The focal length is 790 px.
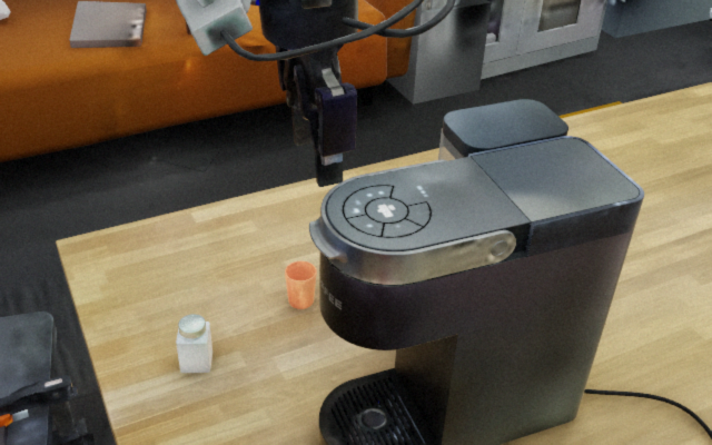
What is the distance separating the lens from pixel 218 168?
8.585 feet

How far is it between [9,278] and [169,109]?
679 mm

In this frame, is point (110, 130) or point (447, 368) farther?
point (110, 130)

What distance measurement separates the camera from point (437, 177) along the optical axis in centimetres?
72.8

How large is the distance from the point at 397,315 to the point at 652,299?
52.8cm

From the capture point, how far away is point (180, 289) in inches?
41.30

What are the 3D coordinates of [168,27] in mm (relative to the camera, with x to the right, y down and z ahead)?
(-576, -600, 2438)

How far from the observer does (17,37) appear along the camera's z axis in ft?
7.707

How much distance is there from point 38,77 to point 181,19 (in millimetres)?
500

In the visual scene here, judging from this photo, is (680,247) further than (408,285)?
Yes

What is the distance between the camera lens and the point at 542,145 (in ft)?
2.559

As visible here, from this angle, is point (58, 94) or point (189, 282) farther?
point (58, 94)

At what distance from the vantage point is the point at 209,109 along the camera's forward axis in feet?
8.165

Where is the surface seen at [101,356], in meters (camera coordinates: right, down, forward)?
(-0.305, 0.161, 0.950)

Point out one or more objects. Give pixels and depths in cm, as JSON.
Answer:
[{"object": "coffee machine", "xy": [492, 229], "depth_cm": 66.7}, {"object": "orange plastic cup", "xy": [295, 270], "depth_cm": 102.8}, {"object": "dark grey lid", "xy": [534, 120], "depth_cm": 81.9}, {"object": "white bottle", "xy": [199, 335], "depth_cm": 90.4}, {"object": "grey rectangular slab", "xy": [104, 19], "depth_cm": 241.0}]

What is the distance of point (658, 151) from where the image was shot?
136.9 centimetres

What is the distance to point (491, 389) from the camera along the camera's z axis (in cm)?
79.5

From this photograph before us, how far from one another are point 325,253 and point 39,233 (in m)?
1.883
